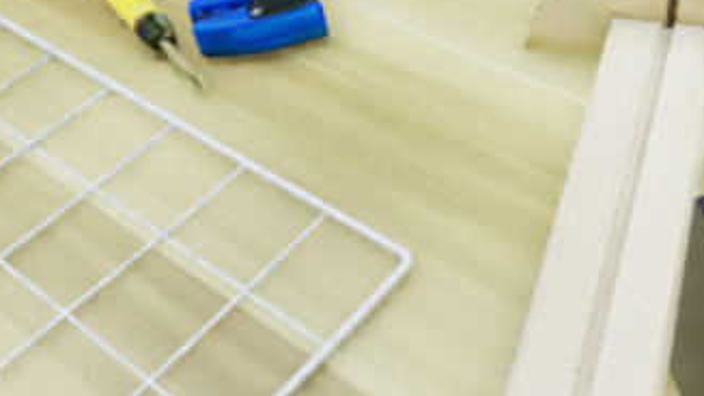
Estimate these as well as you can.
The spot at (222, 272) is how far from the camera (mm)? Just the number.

390

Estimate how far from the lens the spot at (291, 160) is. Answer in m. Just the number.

0.427

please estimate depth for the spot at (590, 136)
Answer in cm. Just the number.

37.0

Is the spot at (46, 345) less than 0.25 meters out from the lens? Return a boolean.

false

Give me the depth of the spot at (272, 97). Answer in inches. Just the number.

18.0

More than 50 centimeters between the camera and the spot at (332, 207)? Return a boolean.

false

